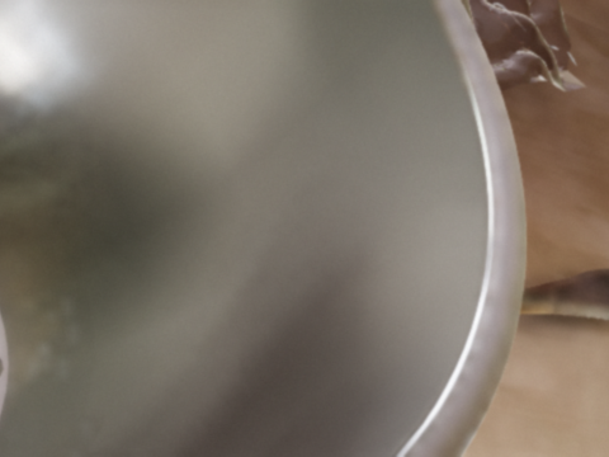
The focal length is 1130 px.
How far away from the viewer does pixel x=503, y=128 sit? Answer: roughly 7.8 in
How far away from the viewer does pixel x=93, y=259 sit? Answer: roughly 10.3 in
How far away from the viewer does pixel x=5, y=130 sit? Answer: roughly 10.7 in
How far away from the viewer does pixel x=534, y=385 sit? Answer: roughly 14.8 in
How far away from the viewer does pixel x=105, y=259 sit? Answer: roughly 10.2 in
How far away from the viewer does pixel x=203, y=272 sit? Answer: roughly 9.7 in
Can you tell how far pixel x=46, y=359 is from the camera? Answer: roughly 9.8 in
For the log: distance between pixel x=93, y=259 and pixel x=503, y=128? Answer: roughly 4.2 in
